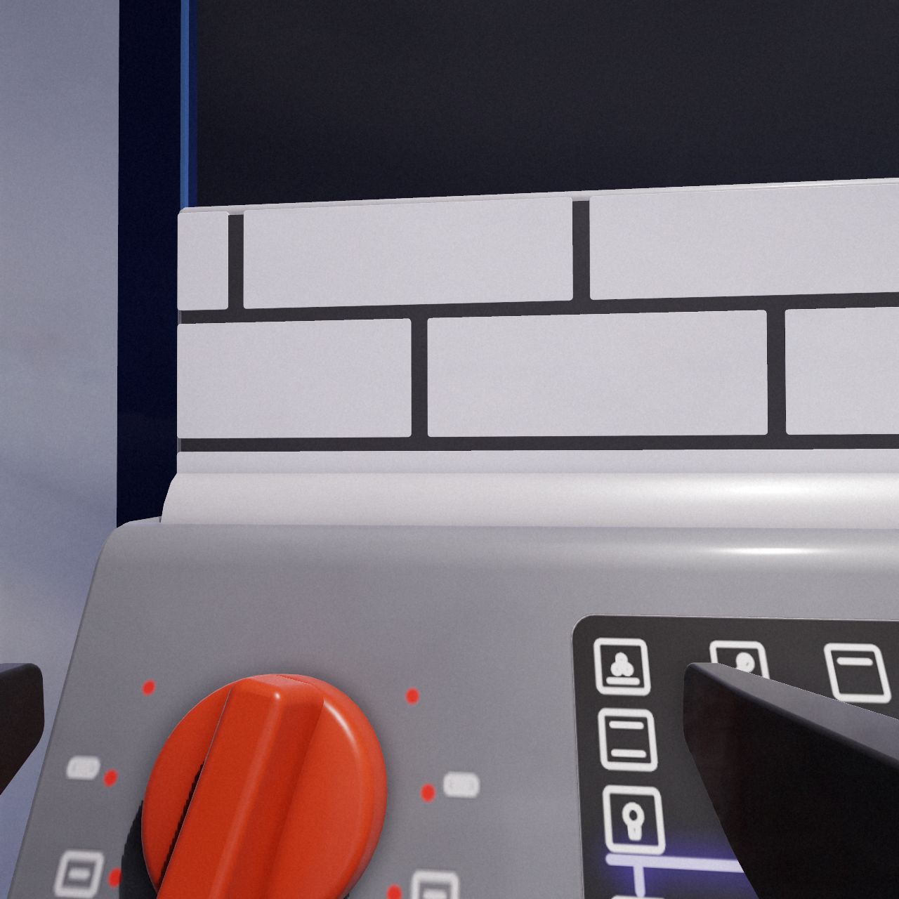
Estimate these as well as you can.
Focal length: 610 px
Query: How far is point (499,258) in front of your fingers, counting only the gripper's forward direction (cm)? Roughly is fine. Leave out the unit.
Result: 6
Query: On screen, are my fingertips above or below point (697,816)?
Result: Above
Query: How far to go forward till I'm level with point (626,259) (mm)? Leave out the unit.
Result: 59
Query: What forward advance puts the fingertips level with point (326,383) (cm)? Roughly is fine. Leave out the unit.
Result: 6
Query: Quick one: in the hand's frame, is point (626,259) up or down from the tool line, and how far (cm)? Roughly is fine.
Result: up by 7
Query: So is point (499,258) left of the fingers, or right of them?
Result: right
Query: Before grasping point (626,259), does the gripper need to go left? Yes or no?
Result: No
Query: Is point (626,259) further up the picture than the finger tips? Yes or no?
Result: Yes
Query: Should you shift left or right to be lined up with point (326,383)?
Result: left
